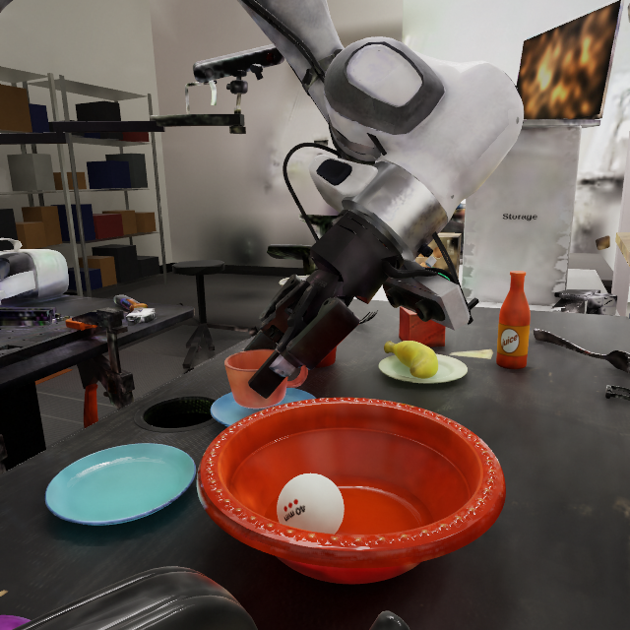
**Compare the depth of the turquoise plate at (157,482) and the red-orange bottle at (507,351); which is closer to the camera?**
the turquoise plate

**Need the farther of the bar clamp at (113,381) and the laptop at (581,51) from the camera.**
the laptop

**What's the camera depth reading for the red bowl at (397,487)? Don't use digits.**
thirty-six centimetres

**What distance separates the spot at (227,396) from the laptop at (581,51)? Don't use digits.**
one hundred twenty-seven centimetres

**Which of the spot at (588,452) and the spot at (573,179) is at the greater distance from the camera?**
the spot at (573,179)

